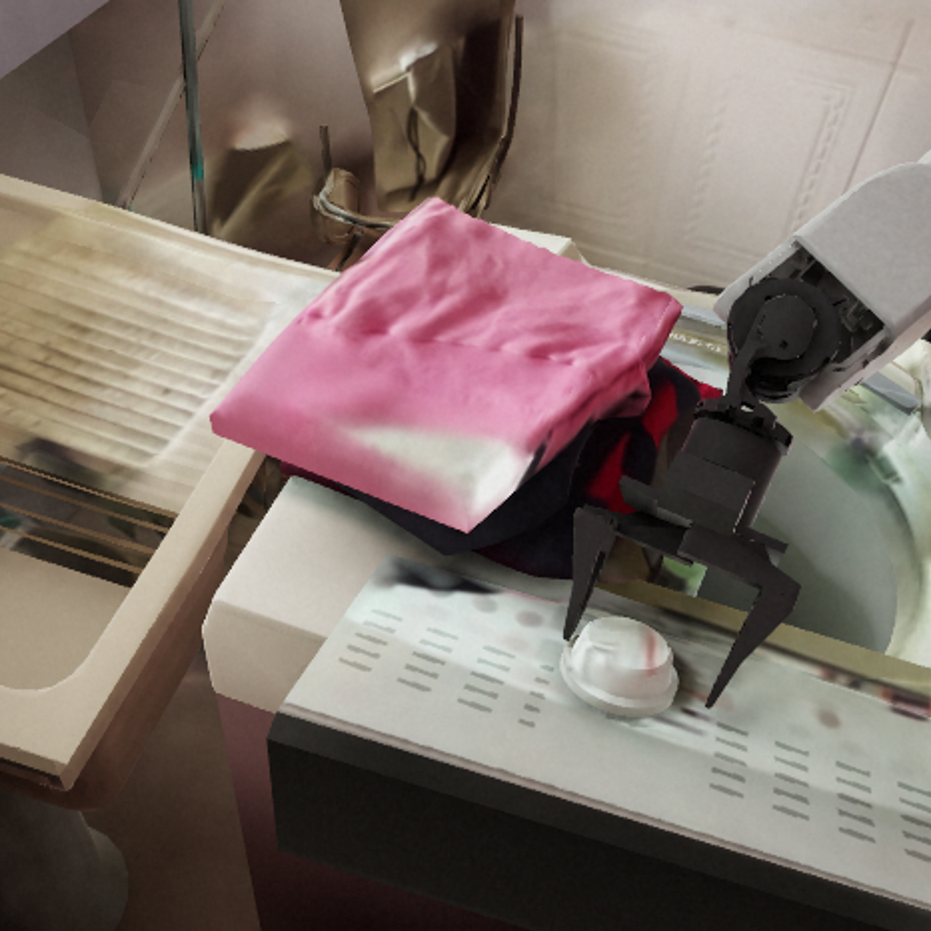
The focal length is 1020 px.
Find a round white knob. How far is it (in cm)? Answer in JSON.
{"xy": [624, 650], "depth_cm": 59.2}
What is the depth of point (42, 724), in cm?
71.4
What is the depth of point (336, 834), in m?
0.597
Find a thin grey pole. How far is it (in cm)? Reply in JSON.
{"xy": [190, 30], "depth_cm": 162.9}
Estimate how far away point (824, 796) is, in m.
0.566
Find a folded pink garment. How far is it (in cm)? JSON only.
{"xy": [376, 406], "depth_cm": 62.7}
